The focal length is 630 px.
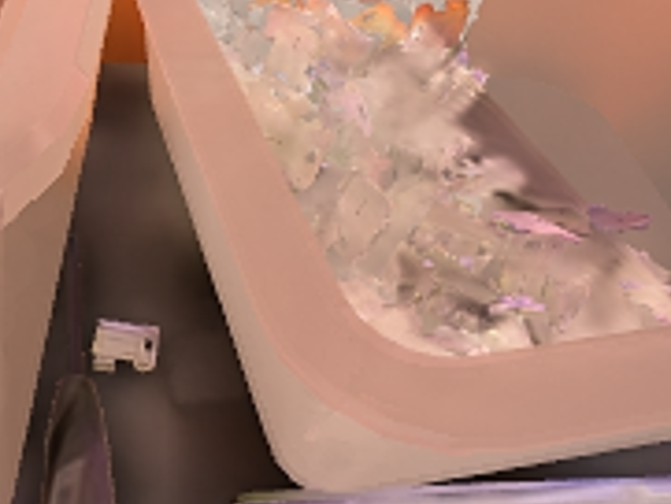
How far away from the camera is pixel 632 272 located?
0.746ft

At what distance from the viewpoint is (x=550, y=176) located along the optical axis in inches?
9.89

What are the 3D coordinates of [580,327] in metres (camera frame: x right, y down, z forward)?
(0.058, 0.021, 0.201)

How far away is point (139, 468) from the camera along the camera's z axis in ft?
0.543

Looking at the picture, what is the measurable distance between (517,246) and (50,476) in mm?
136

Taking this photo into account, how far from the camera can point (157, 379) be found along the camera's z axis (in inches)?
7.28

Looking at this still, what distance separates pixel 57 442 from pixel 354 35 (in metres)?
0.166

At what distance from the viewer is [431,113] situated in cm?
25.6

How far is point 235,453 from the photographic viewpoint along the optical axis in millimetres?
178

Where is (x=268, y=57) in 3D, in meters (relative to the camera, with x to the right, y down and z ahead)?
(-0.027, -0.067, 0.224)

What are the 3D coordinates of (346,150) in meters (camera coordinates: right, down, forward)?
(-0.001, -0.032, 0.211)

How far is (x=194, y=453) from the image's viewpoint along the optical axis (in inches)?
6.84

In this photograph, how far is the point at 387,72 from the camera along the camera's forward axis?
267 millimetres

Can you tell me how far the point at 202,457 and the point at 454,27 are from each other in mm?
180

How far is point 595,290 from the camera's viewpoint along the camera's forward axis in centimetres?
21.5
